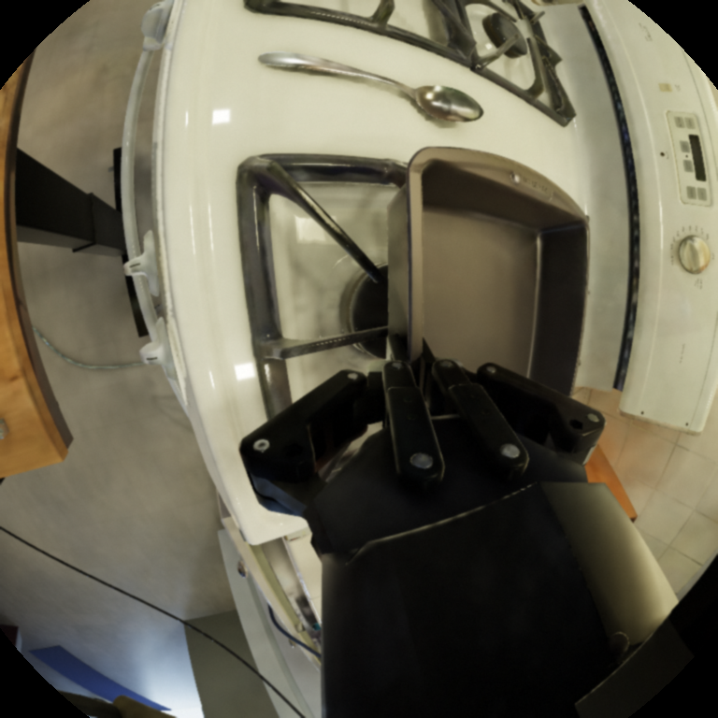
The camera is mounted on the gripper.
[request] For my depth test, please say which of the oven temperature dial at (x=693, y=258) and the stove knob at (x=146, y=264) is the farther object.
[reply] The oven temperature dial
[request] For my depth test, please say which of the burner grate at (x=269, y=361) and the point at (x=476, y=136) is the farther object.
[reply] The point at (x=476, y=136)
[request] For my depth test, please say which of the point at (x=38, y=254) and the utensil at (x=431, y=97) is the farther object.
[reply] The point at (x=38, y=254)
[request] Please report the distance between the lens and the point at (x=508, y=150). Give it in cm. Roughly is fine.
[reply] 26 cm
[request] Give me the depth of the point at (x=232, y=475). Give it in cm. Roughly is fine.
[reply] 20 cm
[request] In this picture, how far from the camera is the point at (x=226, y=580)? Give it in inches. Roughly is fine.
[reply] 51 in
